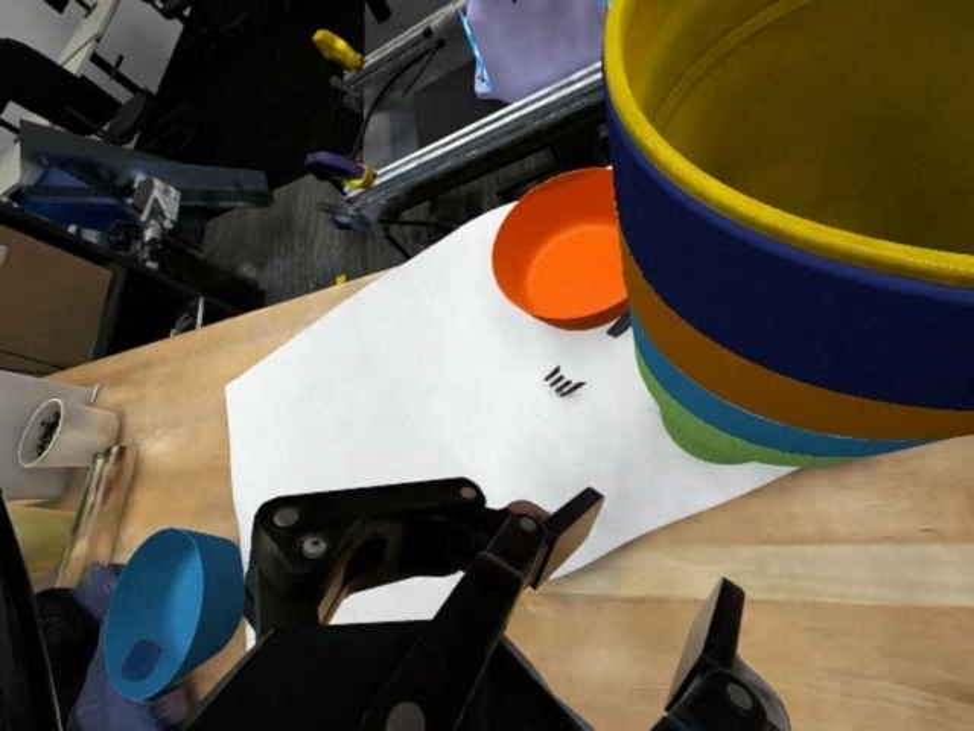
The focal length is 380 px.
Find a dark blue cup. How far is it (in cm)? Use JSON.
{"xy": [719, 282], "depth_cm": 4.8}
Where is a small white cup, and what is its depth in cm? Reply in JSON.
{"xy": [58, 431], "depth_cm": 43.4}
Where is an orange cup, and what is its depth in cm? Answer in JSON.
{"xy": [787, 396], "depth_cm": 6.3}
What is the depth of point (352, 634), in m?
0.069
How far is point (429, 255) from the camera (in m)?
0.371
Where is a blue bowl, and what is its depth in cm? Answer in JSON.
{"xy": [171, 596], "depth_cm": 35.6}
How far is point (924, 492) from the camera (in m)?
0.192
